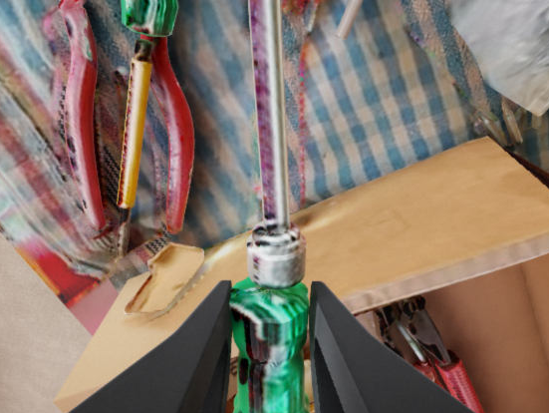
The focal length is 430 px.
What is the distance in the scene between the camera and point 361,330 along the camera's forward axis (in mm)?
83

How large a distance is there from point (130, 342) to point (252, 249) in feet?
0.425

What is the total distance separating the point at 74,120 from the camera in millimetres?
197

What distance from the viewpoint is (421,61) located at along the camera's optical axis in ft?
0.653

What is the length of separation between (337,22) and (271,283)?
14.1 centimetres

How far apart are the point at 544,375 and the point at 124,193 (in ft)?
0.992

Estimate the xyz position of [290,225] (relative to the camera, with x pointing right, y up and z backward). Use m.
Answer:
(0.003, -0.004, -0.093)

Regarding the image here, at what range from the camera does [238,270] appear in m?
0.207

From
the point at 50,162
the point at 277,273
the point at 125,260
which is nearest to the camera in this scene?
the point at 277,273

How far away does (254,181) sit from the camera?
229mm

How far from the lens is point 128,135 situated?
0.191 meters

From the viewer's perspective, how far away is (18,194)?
0.756 ft

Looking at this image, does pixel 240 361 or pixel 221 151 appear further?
pixel 221 151

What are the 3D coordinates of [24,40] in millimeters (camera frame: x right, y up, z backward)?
(-110, 73, -189)

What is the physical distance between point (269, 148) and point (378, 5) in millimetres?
136

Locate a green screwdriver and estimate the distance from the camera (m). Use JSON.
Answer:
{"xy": [265, 300], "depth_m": 0.100}

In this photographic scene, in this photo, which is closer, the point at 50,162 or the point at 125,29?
the point at 125,29

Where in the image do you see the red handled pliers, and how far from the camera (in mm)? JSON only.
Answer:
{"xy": [89, 179], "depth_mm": 213}

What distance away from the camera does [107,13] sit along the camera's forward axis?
0.617 ft
